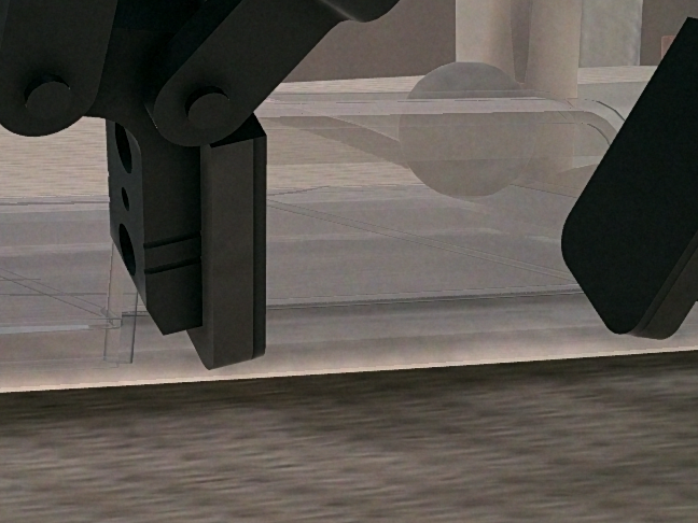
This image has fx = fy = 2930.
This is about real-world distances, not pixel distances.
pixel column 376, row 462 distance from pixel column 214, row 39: 58 mm
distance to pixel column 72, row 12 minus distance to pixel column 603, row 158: -78 mm
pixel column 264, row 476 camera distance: 335 mm
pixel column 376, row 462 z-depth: 343 mm
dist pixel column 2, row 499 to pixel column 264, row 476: 31 mm
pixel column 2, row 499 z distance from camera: 324 mm
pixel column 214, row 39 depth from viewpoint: 316 mm
